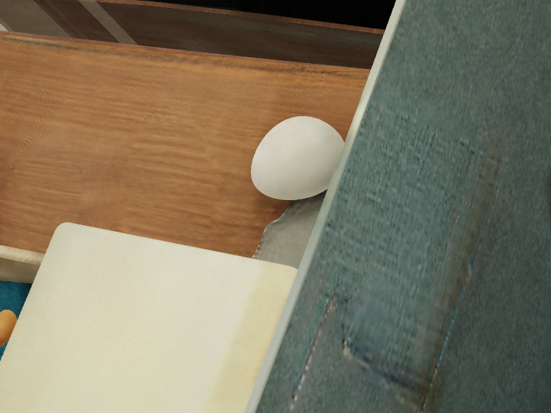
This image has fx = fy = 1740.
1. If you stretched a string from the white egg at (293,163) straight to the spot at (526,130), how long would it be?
About 13.3 cm
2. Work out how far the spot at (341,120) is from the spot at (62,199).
About 18.8 cm
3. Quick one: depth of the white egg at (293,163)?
About 95.6 cm
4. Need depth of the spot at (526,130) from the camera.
About 97.5 cm
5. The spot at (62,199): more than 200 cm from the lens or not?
No
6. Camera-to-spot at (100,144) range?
About 107.9 cm
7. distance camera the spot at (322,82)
About 102.3 cm
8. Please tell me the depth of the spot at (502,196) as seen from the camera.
About 96.1 cm
